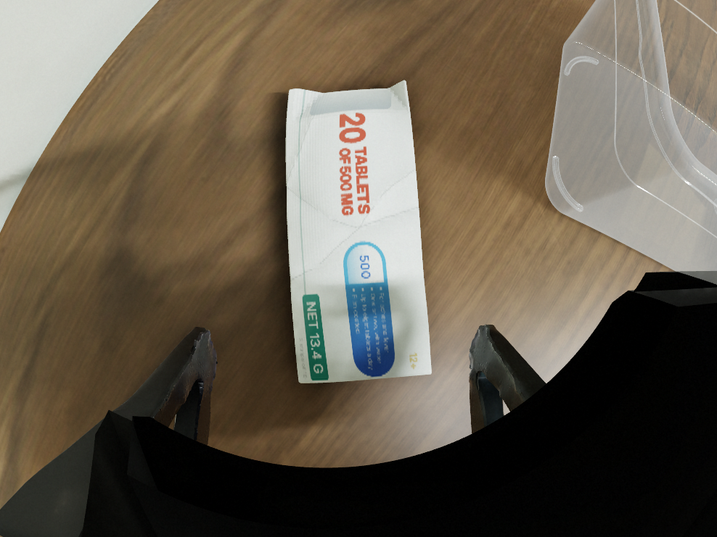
Length of the straight line joining pixel <517, 225> and pixel <265, 288>?
A: 25.9 centimeters B: 12.3 centimeters
B
Looking at this photo, what's the depth of pixel <289, 340>?
A: 30.2 centimeters B: 17.2 centimeters
B
Is pixel <371, 218> nearer the camera than pixel <385, 27> is?
A: No B: Yes
B
Estimate the true distance between pixel <99, 382> and pixel <338, 106>.
A: 18.0 centimeters B: 79.1 centimeters C: 37.8 centimeters D: 165.4 centimeters
A
Depth check: is pixel <338, 106> in front of pixel <517, 225> from the camera's point of view?
A: Yes B: No
A
How far into the scene is pixel <99, 382>, counting from the camera?
A: 16.7 centimeters B: 25.2 centimeters
A
So how far away from us is pixel <265, 288> in this picture?
A: 4.7 centimeters B: 9.0 centimeters C: 33.0 centimeters D: 17.2 centimeters
D
Measure the straight-line distance from pixel <371, 218> to pixel <385, 27>.
A: 17.8 centimeters B: 11.3 centimeters
B
